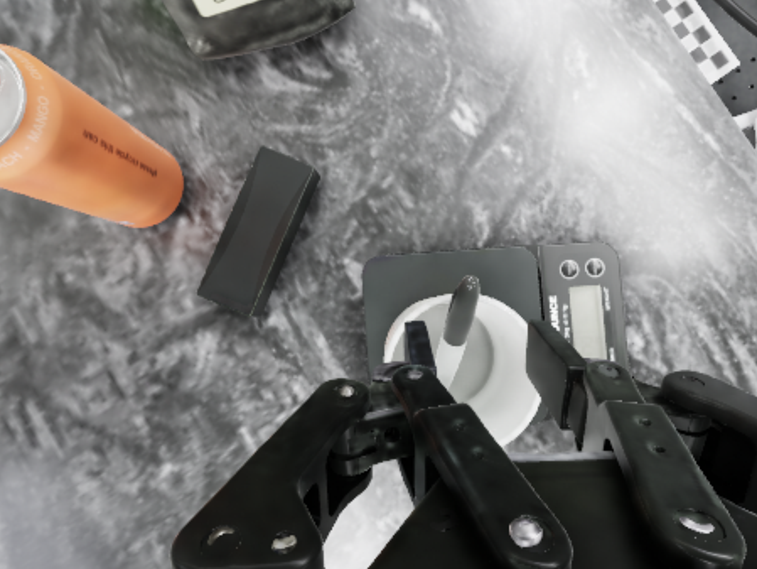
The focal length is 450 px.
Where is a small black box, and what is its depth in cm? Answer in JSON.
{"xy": [277, 203], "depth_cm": 32.9}
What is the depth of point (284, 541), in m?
0.073
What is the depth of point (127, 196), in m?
0.289
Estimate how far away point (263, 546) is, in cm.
7.2
